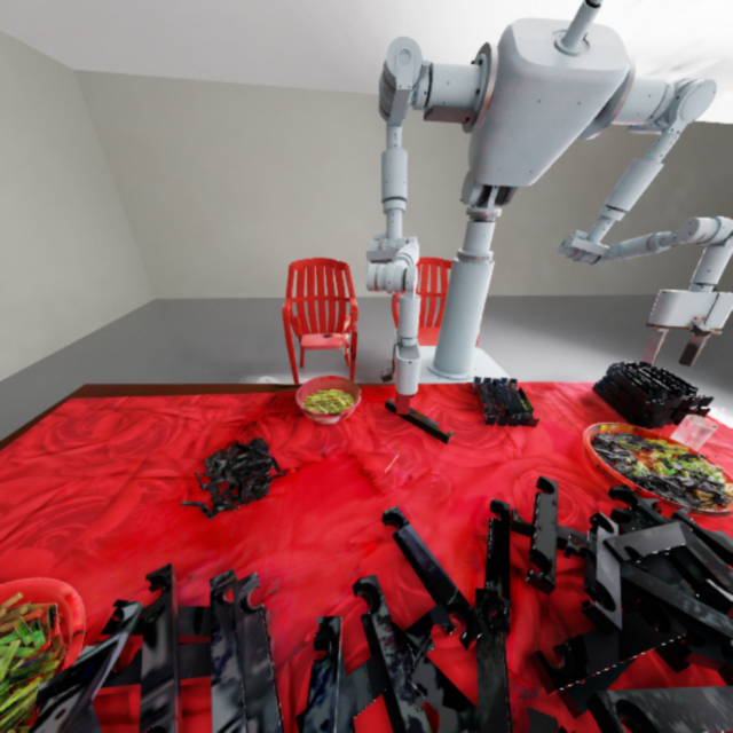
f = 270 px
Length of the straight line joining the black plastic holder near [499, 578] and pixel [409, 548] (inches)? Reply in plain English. A string stretched from the black plastic holder near [499, 578] to pixel [409, 548] would measure 5.3 inches.
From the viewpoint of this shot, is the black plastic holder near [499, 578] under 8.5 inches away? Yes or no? no
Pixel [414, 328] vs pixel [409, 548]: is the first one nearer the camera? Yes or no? no
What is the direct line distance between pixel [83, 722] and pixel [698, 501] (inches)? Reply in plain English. Going straight from pixel [83, 722] to pixel [698, 501] covers 36.4 inches.
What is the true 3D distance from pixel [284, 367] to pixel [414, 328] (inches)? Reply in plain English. Pixel [414, 328] lies at a distance from pixel [284, 367] of about 63.6 inches.
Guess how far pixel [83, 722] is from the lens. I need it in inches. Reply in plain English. Measured from the camera, pixel [83, 722] is 10.5 inches away.
